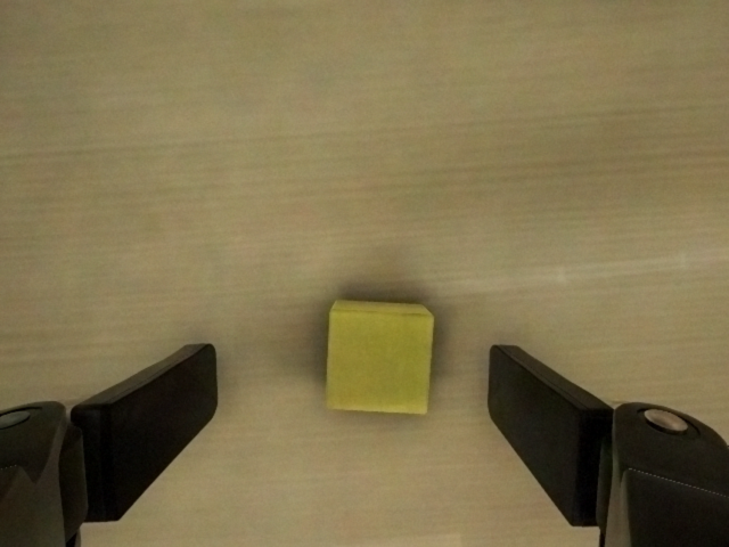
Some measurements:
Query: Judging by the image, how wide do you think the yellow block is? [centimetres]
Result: 3 cm
